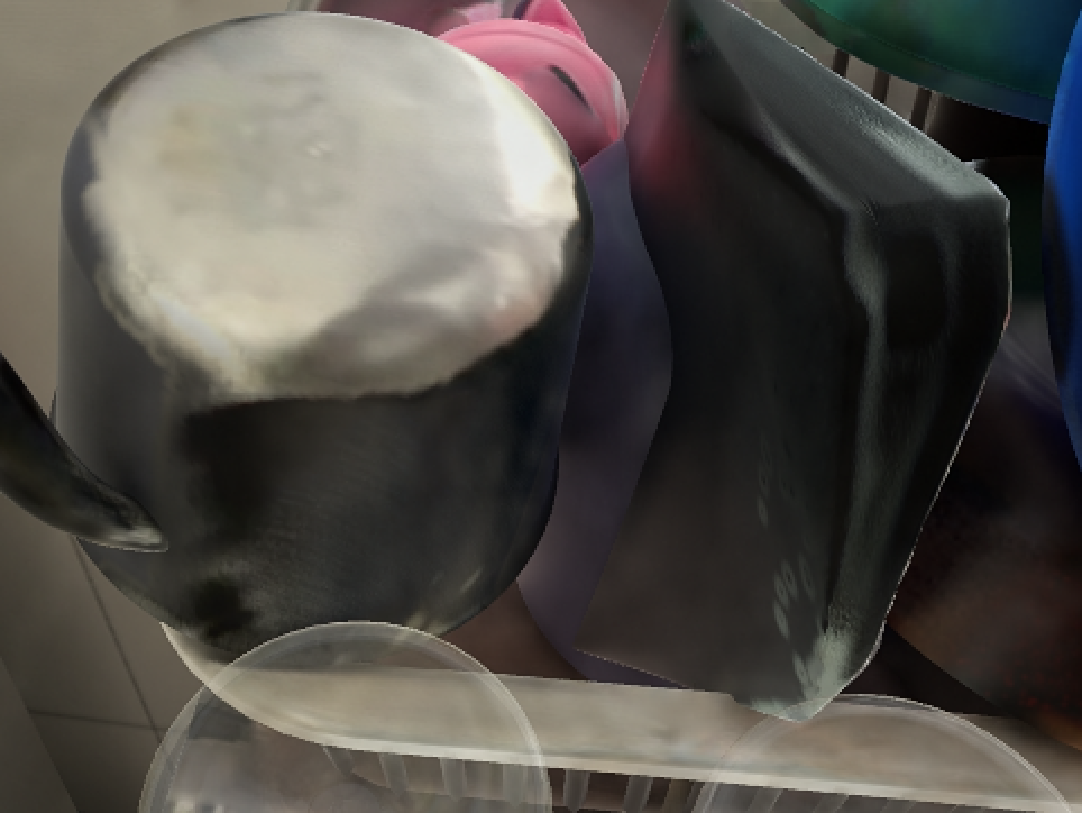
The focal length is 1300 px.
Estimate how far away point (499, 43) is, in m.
0.355
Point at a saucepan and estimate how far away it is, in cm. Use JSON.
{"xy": [371, 299], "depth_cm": 24.1}
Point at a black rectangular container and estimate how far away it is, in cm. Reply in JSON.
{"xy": [753, 594], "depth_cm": 26.6}
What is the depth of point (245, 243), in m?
0.244
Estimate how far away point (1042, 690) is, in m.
0.273
